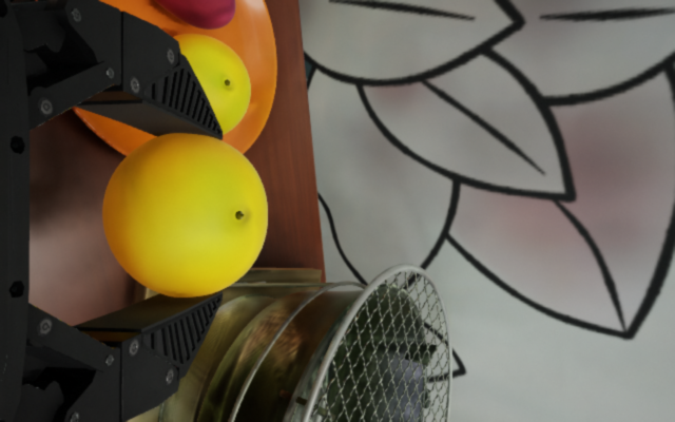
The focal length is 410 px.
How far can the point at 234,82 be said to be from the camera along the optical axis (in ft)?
0.966

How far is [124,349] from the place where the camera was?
4.83 inches

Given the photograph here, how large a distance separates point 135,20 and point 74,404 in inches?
4.35

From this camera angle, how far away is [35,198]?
25.2cm

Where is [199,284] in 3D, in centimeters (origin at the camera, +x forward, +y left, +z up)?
(17.1, 5.7, -3.0)

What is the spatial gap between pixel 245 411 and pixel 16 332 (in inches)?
7.77

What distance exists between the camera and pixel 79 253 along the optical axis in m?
0.275

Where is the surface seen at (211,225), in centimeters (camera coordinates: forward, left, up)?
(16.4, 5.0, -0.6)

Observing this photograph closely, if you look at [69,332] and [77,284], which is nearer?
[69,332]

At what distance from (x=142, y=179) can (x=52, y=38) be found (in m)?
0.066

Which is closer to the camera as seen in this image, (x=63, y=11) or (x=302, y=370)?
(x=63, y=11)

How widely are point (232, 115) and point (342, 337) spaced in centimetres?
17.7

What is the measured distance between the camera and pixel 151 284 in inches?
6.65

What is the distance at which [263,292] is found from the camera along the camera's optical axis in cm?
38.7

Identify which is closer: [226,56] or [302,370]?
[302,370]

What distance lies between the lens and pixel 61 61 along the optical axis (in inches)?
4.43

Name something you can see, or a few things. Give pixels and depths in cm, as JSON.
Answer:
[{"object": "round wire grill", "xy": [308, 414], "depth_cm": 19.4}, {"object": "orange", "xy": [197, 213], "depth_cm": 16.0}]

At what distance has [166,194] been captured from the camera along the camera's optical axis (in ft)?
0.513
